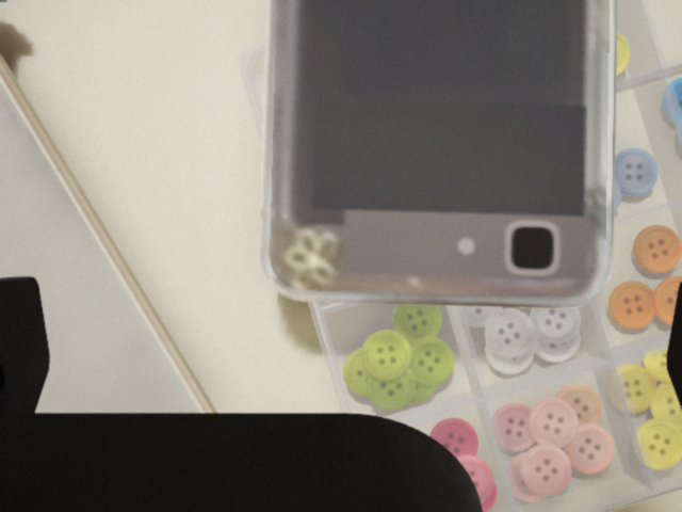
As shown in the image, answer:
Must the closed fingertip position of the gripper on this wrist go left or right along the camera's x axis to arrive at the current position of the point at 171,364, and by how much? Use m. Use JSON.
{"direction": "left", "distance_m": 0.042}

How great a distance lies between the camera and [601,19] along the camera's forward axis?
17.1 cm

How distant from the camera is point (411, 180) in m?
0.169

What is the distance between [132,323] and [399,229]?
0.066m

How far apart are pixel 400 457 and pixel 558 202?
0.484ft

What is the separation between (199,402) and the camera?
184mm

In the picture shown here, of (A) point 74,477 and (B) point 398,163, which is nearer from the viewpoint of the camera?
(A) point 74,477

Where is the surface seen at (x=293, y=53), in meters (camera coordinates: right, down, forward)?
(-0.010, -0.043, 0.170)

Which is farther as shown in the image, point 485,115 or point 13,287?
point 485,115

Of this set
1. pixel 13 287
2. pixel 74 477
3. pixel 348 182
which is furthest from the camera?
pixel 348 182

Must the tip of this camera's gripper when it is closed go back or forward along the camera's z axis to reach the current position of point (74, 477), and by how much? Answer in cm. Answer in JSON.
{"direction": "back", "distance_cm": 8.4}

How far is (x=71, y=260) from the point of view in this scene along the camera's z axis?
18.4 centimetres

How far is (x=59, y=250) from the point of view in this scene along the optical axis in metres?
0.184

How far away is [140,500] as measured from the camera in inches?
1.12

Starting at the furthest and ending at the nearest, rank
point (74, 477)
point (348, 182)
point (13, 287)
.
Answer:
point (348, 182) > point (13, 287) > point (74, 477)

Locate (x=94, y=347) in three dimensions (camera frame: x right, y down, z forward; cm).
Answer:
(-5.7, 2.1, 18.4)

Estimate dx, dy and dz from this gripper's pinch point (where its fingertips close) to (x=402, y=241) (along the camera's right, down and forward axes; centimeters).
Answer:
(1.1, -1.2, 5.5)

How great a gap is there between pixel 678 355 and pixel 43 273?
0.451ft

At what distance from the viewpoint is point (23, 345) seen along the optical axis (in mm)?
106

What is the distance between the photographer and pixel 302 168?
16.9 centimetres

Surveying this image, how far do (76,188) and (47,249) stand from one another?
1.6 cm

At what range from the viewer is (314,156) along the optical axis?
0.169 m

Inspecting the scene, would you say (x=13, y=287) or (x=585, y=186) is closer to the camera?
(x=13, y=287)

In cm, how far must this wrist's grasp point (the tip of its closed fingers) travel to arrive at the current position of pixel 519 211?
6.9

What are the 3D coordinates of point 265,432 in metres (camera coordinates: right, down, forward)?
(-0.003, 0.007, 0.031)

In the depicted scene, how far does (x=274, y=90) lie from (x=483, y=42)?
46mm
